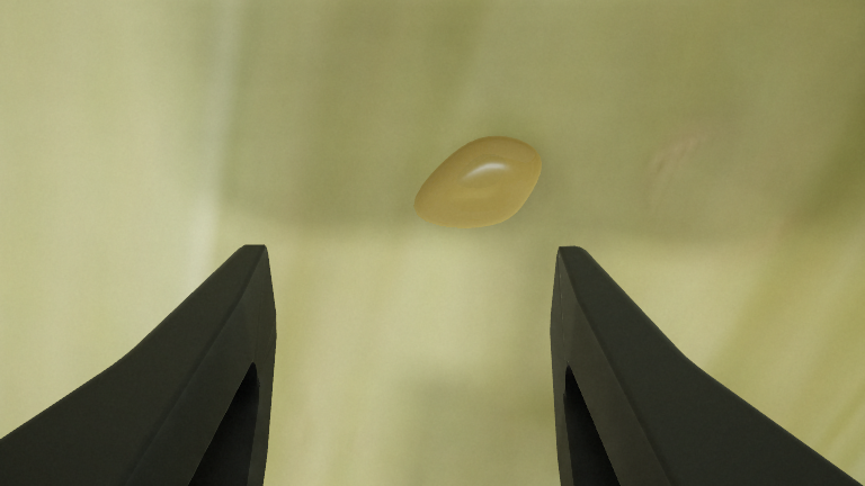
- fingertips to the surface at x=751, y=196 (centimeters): 6.6
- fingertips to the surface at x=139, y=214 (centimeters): 6.7
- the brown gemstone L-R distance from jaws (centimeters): right by 1.2
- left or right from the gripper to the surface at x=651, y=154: right
